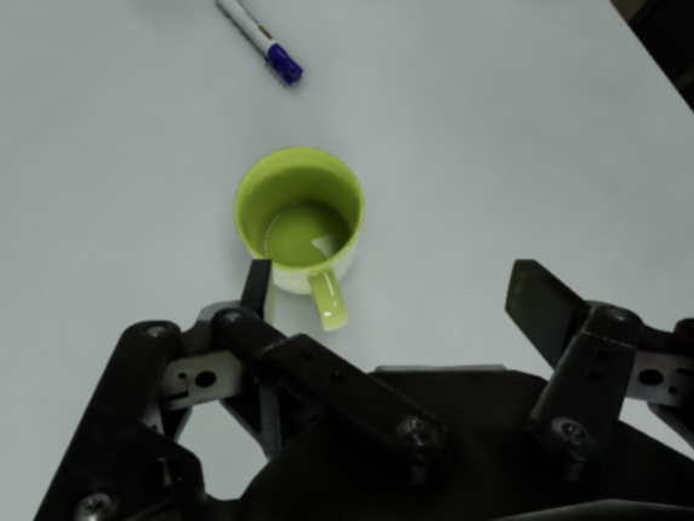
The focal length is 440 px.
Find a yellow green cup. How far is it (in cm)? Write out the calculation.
Location: (277, 208)
Edges: (285, 290), (308, 147)
Span in pixels = sqrt((308 - 285)**2 + (290 - 147)**2) = 145 px
True span ~ 11.1 cm
Depth = focal length * true span / span in pixels = 440 * 11.1 / 145 = 33.7 cm
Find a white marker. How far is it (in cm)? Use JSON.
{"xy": [234, 5], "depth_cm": 41.9}
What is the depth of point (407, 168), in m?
0.388
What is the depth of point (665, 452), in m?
0.076
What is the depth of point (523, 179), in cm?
38.2
